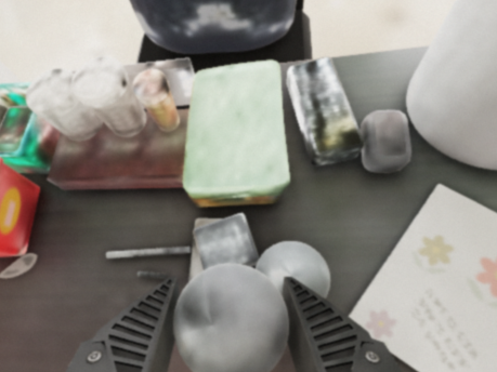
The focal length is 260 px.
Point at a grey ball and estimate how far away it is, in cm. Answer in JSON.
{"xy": [225, 347], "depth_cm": 10.0}
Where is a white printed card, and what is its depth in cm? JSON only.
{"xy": [491, 310], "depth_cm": 19.4}
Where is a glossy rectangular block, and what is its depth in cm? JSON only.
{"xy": [328, 130], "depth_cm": 24.2}
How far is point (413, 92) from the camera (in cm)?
24.4
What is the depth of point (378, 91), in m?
0.274
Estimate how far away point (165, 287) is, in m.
0.128
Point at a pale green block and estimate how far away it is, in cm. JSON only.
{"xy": [242, 145], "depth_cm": 22.8}
